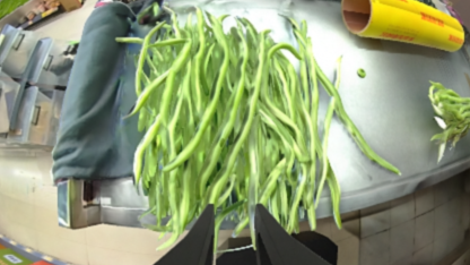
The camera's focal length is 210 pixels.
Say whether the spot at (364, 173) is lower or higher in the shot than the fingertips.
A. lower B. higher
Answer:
B. higher
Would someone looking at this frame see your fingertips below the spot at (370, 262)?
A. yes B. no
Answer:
B. no
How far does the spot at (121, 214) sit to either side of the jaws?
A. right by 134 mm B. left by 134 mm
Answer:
B. left by 134 mm
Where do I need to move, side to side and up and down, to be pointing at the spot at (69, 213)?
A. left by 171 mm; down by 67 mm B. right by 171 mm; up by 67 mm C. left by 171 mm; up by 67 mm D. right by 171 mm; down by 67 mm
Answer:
A. left by 171 mm; down by 67 mm
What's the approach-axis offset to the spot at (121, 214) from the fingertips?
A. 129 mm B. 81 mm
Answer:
B. 81 mm
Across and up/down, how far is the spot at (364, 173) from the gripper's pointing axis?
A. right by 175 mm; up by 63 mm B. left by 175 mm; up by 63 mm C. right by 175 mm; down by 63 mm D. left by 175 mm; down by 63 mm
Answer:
C. right by 175 mm; down by 63 mm
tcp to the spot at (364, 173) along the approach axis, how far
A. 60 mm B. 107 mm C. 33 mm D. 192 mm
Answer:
B. 107 mm
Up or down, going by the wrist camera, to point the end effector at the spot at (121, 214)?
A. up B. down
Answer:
B. down
